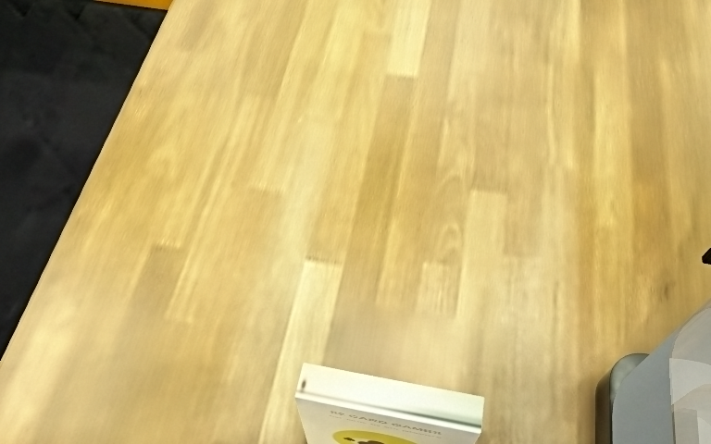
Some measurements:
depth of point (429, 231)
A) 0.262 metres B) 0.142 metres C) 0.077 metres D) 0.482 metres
D)
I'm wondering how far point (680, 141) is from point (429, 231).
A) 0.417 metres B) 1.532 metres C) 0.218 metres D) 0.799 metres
C)
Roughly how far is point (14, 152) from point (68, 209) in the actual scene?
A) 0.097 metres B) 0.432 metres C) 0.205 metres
C)
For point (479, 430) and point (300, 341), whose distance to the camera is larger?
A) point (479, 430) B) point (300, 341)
B)
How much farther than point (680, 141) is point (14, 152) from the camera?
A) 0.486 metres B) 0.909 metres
B)
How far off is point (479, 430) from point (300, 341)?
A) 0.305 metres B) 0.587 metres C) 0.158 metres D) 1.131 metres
C)
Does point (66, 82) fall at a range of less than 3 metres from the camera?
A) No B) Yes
B)
